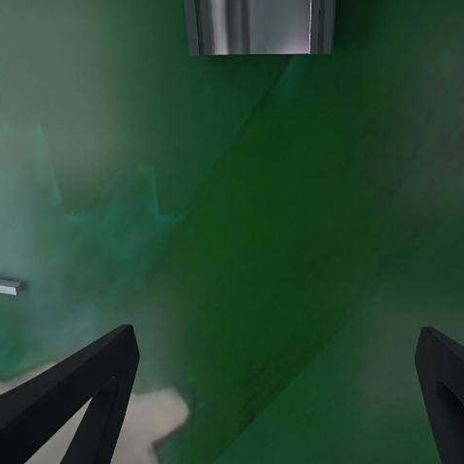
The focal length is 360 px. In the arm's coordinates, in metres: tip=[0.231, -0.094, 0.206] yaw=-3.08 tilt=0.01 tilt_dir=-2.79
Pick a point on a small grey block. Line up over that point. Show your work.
Small grey block: pixel (4, 284)
Going straight down, the gripper lands at: (275, 183)
Gap right in the image ≈ -0.197 m
Gap up in the image ≈ -0.074 m
Image right, in the arm's axes = (cos(yaw), sin(yaw)) = (cos(-3.08), sin(-3.08)) = (-0.998, -0.062)
Image up, in the arm's axes = (-sin(yaw), cos(yaw)) = (0.062, -0.998)
Move = gap right × image right + gap up × image up = -0.197 × (-0.998, -0.062) + (-0.074) × (0.062, -0.998) = (0.192, 0.086) m
New position = tip + move = (0.231, -0.094) + (0.192, 0.086) = (0.423, -0.008) m
Distance to move = √(0.192² + 0.086²) = 0.210 m
Already lined up (within 0.02 m)? 0.210 ≥ 0.02, so no
